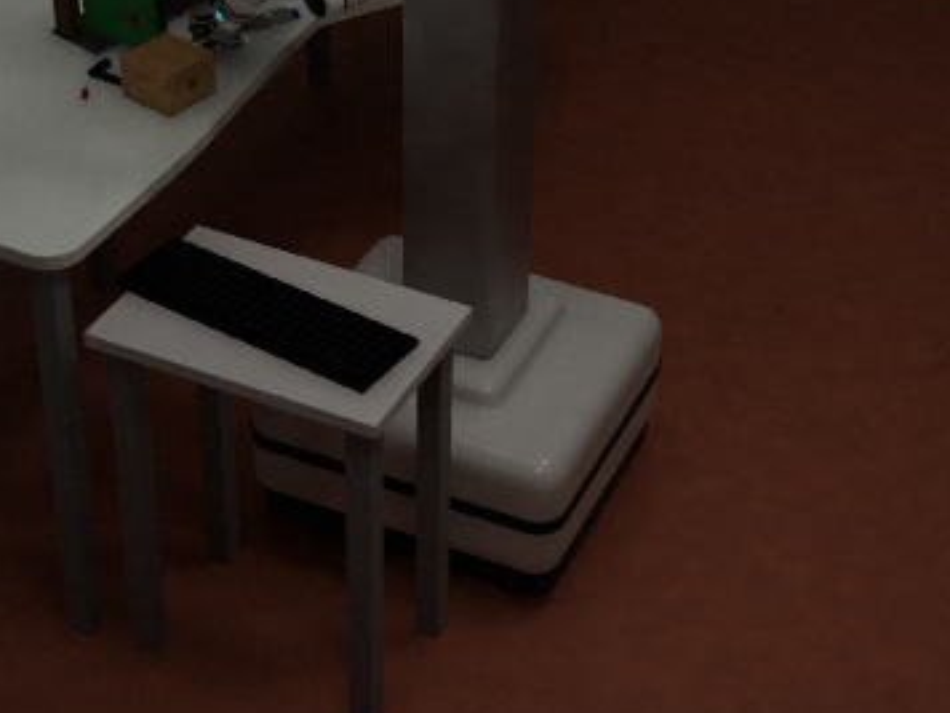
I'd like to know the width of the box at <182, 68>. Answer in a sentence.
I'd estimate 0.15 m.
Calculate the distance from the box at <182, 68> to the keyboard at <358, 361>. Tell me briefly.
0.58 m or so.
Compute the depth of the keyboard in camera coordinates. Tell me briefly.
Around 2.98 m.
